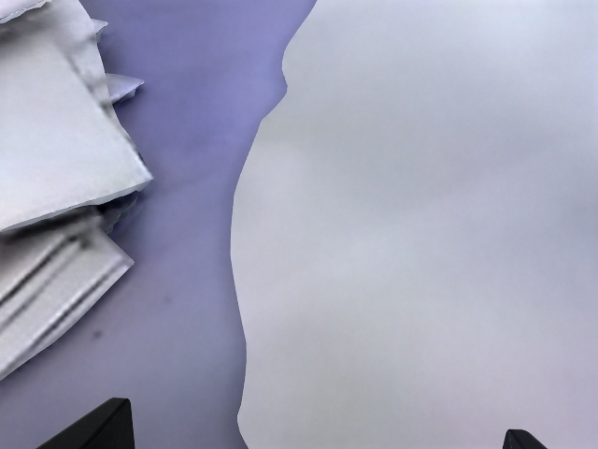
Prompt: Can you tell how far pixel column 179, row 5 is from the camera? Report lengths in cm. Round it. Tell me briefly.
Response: 37 centimetres, roughly.

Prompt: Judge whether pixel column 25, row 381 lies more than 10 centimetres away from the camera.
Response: yes

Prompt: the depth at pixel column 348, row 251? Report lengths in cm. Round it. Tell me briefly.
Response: The camera is 27 centimetres from pixel column 348, row 251.

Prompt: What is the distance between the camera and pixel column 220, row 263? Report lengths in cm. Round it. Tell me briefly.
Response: 28 centimetres, roughly.

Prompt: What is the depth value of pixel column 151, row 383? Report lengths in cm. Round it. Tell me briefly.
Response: 25 centimetres, roughly.

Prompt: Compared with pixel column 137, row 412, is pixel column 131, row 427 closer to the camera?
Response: yes

